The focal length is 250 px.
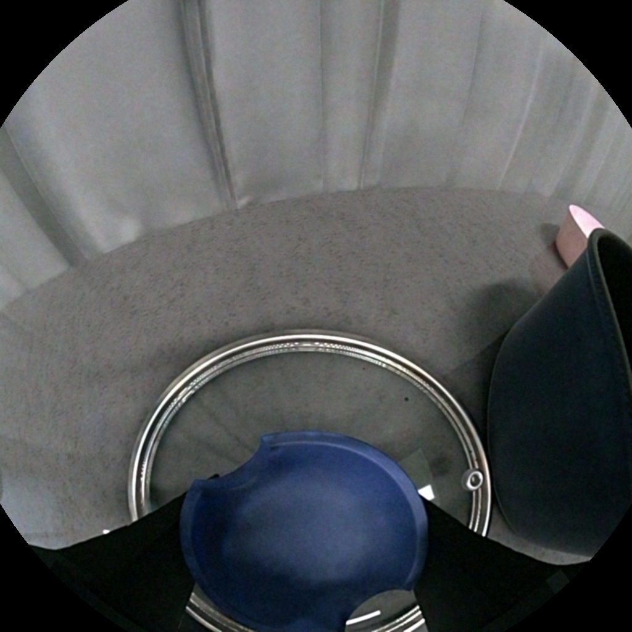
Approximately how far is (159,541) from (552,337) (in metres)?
0.140

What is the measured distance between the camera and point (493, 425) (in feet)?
0.300

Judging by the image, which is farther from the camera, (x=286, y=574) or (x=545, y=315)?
(x=545, y=315)

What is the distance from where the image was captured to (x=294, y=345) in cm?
12.2

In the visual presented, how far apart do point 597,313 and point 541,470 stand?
0.059 metres

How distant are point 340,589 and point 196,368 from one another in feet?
0.351

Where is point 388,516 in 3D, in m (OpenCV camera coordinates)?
(0.018, 0.051, 0.049)

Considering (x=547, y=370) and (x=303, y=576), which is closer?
(x=303, y=576)

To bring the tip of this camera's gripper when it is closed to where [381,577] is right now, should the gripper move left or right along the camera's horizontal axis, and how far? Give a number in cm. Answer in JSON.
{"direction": "right", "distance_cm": 2.0}

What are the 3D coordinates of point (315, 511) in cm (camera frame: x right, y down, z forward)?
(0.0, 5.1, 5.3)

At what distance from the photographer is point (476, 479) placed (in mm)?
70

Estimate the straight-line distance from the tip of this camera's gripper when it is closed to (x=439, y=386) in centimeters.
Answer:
7.6

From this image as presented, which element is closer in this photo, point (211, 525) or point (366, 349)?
point (211, 525)

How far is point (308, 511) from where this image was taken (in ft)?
0.173

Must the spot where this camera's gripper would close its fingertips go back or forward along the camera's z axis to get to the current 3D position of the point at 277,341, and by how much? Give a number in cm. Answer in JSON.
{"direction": "forward", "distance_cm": 4.9}

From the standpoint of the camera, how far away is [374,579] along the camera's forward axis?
38 millimetres

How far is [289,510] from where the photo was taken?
0.053 metres

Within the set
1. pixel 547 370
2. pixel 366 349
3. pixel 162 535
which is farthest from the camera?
pixel 366 349

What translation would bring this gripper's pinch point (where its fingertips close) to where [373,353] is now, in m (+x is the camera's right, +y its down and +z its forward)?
(0.031, -0.042, 0.048)

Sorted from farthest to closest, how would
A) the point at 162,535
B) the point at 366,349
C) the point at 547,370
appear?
1. the point at 366,349
2. the point at 547,370
3. the point at 162,535

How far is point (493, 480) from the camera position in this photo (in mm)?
82

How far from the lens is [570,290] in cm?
6.4

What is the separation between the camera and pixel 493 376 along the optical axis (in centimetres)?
10.8

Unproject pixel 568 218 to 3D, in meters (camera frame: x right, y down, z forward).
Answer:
(0.253, -0.098, 0.149)

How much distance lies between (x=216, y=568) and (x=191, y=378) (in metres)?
0.086

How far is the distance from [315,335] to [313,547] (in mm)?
90

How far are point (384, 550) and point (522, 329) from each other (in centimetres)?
11.6
